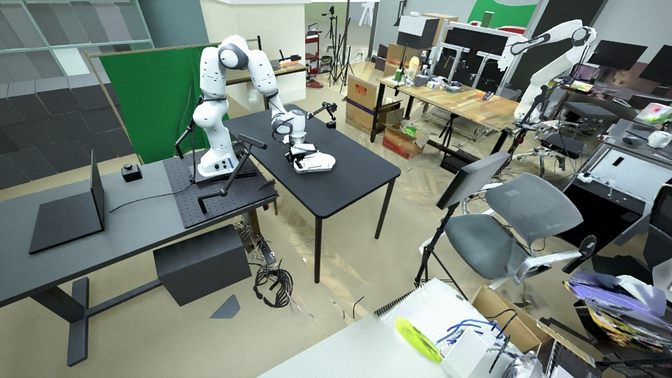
Q: How far does the spot at pixel <323, 140> sit from the laptop @ <52, 218>? (Unit: feet) A rough figure will do. Just the number.
A: 5
Q: How far does the white board @ <315, 159> sit from the spot at pixel <188, 258>? (Unit: feet) A rough figure will do. Just the number.
A: 3
Q: How far does the spot at pixel <192, 280> sit from the spot at pixel <110, 206>? (Unit: feet) A rough figure will do. Just the number.
A: 2
Q: How far does the spot at pixel <351, 176> sit from the spot at pixel <149, 192>? (Unit: feet) A rough figure will do. Just the number.
A: 4
Q: What distance separates the white board @ <315, 159> from the camera? (Unit: feet) A rough figure will do. Just the number.
A: 5
